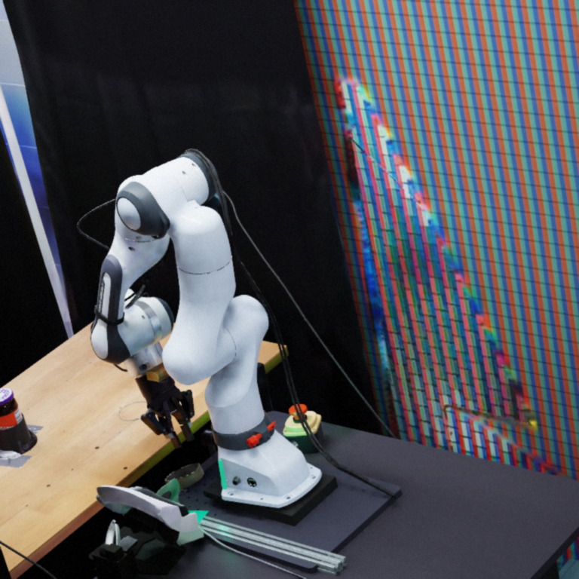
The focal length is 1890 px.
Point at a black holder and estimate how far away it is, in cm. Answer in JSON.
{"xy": [16, 444], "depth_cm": 432.3}
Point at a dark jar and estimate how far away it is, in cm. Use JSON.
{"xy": [7, 414], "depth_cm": 429.4}
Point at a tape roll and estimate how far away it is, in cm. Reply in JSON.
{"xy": [190, 476], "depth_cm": 404.6}
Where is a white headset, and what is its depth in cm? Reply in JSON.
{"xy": [172, 531], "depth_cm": 378.6}
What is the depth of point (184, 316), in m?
3.75
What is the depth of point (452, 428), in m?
4.67
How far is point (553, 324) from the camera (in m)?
4.31
